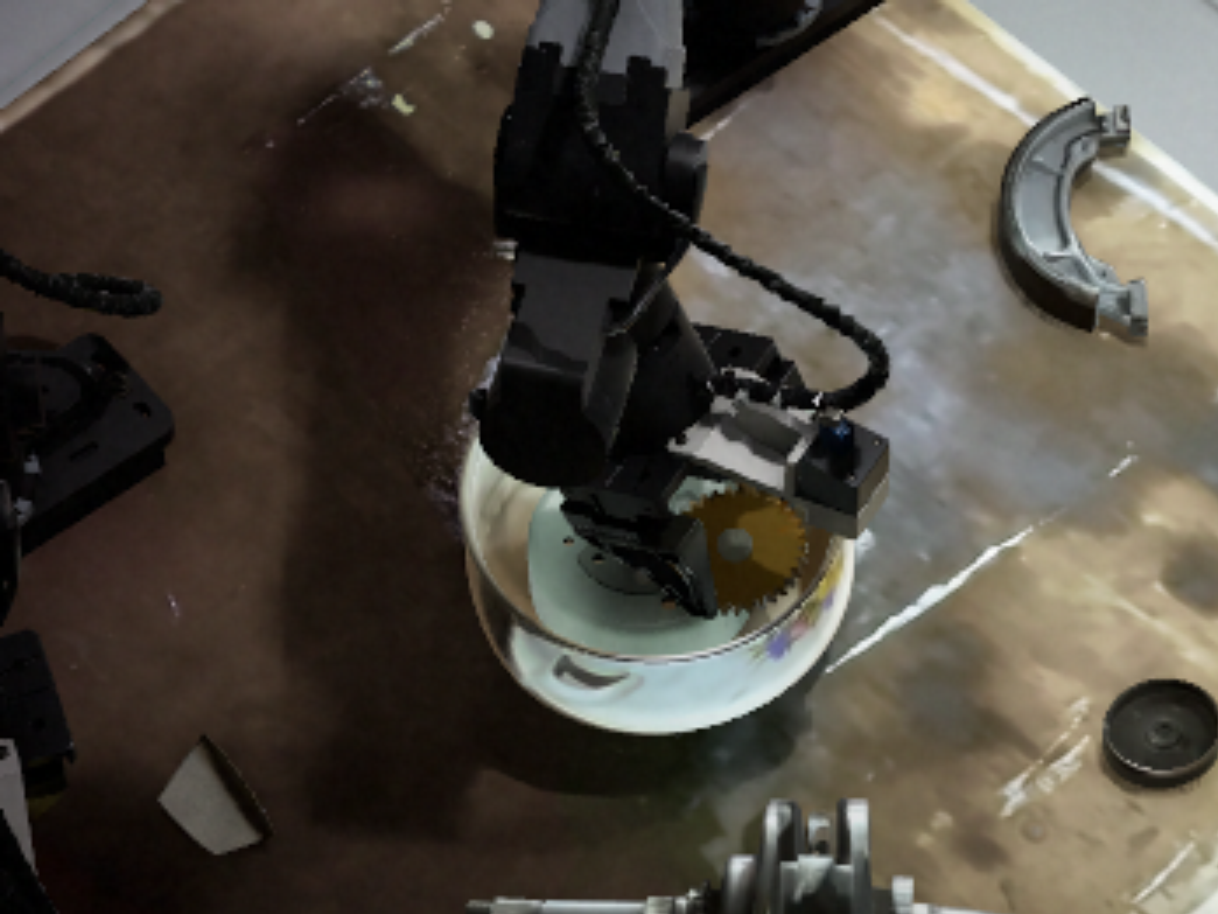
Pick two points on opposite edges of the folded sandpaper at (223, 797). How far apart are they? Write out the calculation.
Actual size ≈ 3.5 cm
Endpoints: (189, 832), (244, 777)
Apparent size = sqrt((244 - 189)^2 + (832 - 777)^2) = 78 px
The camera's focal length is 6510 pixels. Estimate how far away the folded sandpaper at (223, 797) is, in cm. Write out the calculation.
Depth = focal length * actual size / apparent size = 6510 * 3.5 / 78 = 292.1 cm
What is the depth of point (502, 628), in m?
2.91
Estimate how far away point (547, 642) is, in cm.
288.9
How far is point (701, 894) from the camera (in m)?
2.83
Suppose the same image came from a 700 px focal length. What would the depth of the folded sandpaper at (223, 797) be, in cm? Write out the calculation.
Depth = focal length * actual size / apparent size = 700 * 3.5 / 78 = 31.4 cm
